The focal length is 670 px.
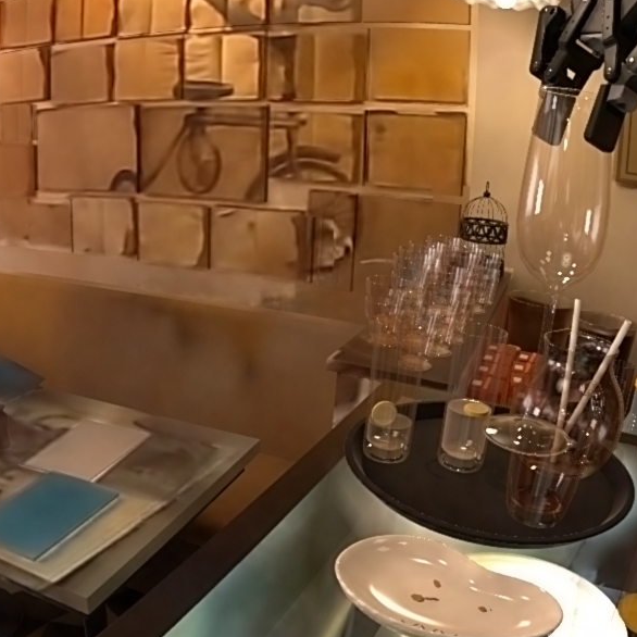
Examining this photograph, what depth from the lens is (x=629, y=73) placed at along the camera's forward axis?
35.0 cm

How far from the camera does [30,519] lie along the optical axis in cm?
128.3

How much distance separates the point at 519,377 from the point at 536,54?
3.325 feet

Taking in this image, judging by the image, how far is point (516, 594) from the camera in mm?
526

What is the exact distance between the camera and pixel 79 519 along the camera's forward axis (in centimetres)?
130.8

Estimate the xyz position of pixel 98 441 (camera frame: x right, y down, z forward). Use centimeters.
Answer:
(-57.3, 32.2, 167.5)

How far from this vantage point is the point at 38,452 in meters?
1.584

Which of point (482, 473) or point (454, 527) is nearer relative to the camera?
point (454, 527)

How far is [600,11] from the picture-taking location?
38.2cm

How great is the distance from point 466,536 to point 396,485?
0.125m

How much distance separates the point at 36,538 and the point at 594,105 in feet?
4.117

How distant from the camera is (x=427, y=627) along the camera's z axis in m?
0.485

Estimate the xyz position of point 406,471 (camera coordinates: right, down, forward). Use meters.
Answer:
(0.103, 0.175, 0.764)

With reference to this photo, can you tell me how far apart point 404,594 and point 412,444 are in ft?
1.049

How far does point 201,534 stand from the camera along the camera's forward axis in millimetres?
1956

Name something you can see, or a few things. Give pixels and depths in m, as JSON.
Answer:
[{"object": "kidney shaped plate", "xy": [484, 610], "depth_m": 0.509}, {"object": "champagne flute", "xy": [565, 186], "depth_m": 0.382}]
